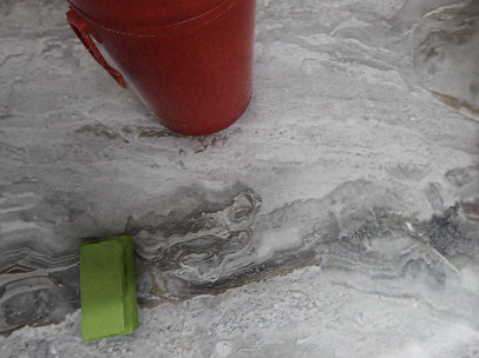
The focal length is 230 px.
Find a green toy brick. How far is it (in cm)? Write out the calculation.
Location: (106, 284)
Edges: (103, 239), (110, 336)
Apparent size = sqrt((110 - 103)^2 + (336 - 239)^2) = 97 px
Actual size ≈ 6.2 cm
Distance = focal length * actual size / apparent size = 230 * 6.2 / 97 = 14.7 cm
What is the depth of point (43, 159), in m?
0.182
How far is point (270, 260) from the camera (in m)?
0.163
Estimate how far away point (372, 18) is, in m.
0.204
